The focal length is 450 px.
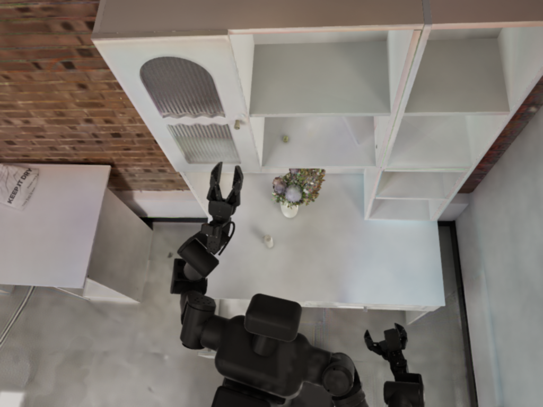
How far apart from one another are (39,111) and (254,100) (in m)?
1.09

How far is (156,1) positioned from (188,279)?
3.079 ft

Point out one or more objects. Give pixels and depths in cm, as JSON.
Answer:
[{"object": "white cabinet door", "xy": [189, 110], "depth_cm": 123.8}]

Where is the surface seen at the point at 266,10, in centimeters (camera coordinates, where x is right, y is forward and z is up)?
(-1.1, 96.9, 41.4)

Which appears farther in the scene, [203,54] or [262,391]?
[262,391]

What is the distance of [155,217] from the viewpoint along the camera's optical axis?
283.2cm

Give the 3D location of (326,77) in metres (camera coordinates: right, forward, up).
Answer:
(0.157, 1.279, 0.357)

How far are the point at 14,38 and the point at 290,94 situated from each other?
0.94 meters

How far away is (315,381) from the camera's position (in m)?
1.27

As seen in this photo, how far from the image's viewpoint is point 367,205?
187.1 centimetres

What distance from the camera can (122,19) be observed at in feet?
3.27

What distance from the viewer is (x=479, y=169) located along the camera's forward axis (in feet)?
7.12

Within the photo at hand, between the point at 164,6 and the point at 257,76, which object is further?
the point at 257,76

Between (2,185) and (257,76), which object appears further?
(2,185)

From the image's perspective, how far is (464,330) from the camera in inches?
96.97

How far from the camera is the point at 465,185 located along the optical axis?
2.34 m

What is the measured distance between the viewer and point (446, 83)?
1236 mm

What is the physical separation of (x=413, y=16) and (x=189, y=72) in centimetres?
51.9
